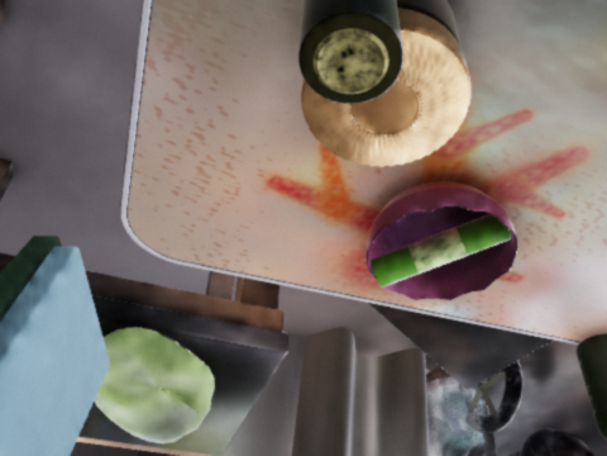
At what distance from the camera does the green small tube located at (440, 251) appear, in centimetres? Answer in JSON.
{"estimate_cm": 27.3}
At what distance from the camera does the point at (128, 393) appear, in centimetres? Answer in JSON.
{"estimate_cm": 53.3}
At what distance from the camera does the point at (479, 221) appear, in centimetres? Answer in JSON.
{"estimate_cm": 27.2}
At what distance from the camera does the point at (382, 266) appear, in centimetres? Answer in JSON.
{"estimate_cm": 27.8}
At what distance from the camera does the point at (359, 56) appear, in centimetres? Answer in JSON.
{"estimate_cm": 13.8}
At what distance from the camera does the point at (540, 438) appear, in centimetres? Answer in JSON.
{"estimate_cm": 149.2}
